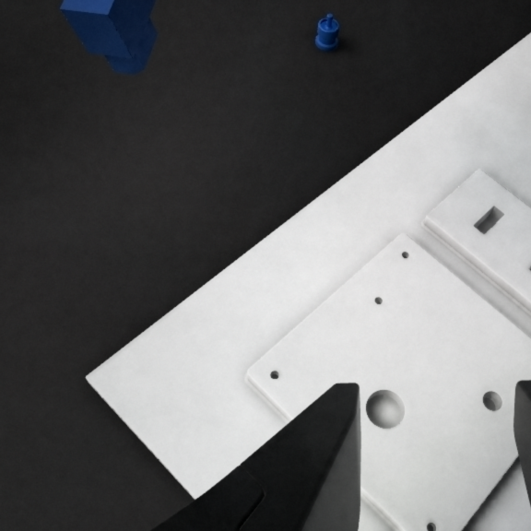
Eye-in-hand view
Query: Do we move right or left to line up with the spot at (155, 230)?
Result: left
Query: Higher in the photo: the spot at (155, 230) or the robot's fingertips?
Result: the spot at (155, 230)
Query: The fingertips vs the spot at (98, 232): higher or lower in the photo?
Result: lower
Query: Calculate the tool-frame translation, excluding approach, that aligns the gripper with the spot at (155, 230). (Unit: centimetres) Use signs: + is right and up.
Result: [-12.2, -2.0]
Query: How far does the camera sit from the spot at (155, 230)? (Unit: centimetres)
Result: 32.0
